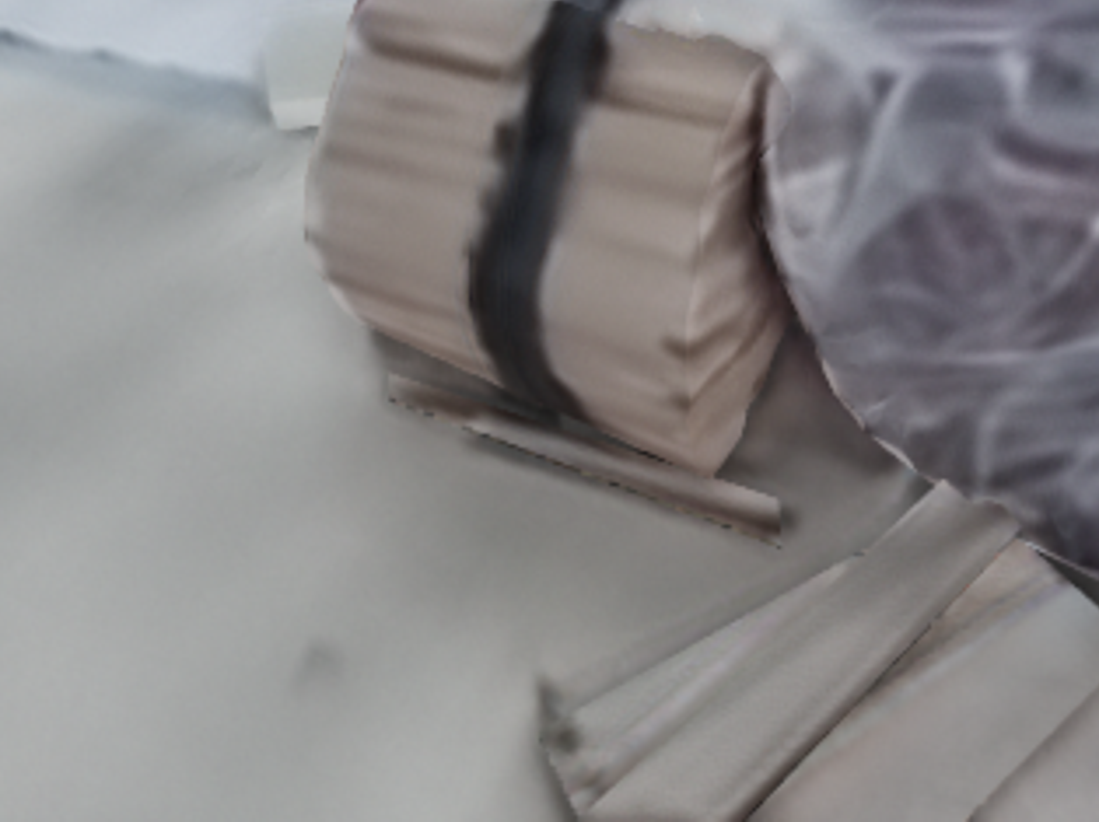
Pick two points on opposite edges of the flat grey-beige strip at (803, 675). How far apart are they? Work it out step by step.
Actual size ≈ 3.5 cm
Edges: (770, 640), (843, 718)
Size in the image = sqrt((843 - 770)^2 + (718 - 640)^2) = 107 px
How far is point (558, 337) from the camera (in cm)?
45.3
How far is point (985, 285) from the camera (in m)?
0.403
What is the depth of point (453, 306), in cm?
48.3
